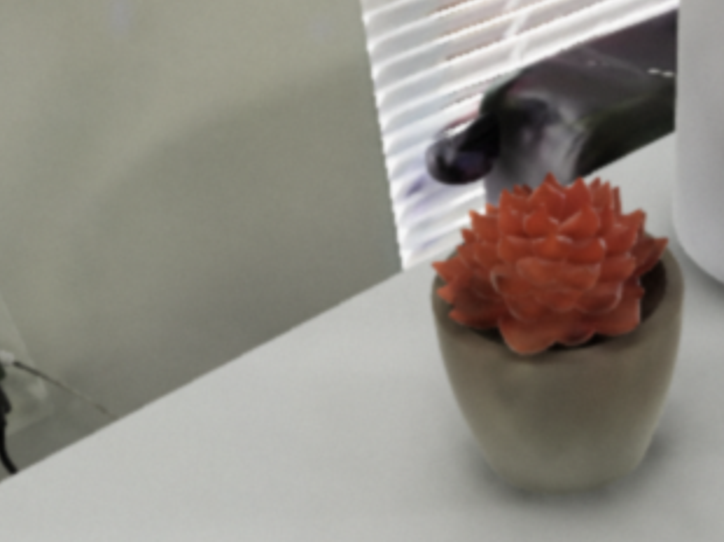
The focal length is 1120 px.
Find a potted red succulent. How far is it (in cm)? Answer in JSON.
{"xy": [564, 286], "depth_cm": 25.1}
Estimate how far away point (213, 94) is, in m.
0.72
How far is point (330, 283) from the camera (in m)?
0.86
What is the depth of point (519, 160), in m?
0.87
